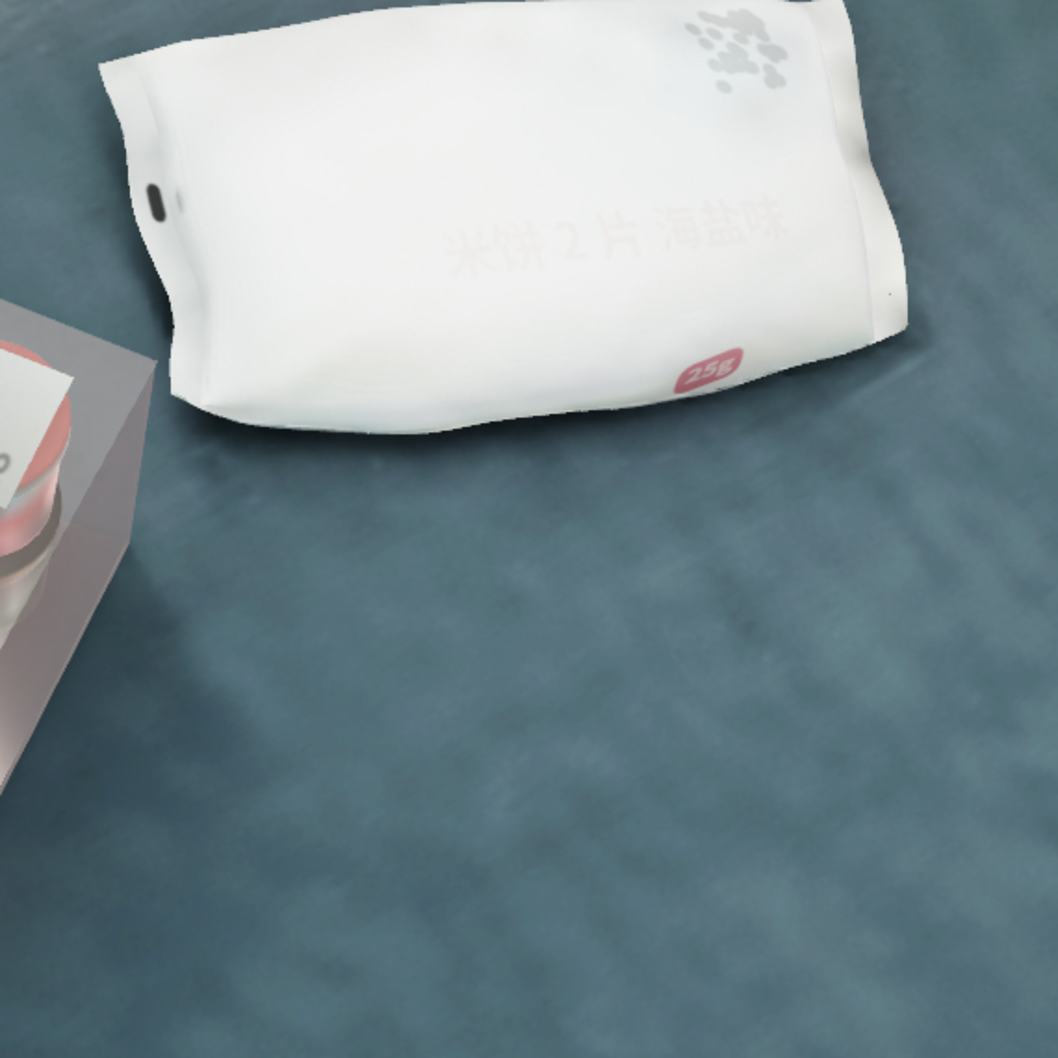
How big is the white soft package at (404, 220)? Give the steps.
Physical size: about 16.9 cm
Endpoints: (150, 252), (872, 163)
Size in the image = sqrt((872 - 150)^2 + (252 - 163)^2) = 727 px
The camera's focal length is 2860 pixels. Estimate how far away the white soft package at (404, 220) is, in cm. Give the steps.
Depth = focal length * physical size / size in the image = 2860 * 16.9 / 727 = 66.5 cm
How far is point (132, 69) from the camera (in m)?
0.632
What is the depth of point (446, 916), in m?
0.583
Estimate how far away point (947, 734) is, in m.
0.626
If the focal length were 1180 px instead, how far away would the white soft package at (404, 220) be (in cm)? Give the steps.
Depth = focal length * physical size / size in the image = 1180 * 16.9 / 727 = 27.4 cm
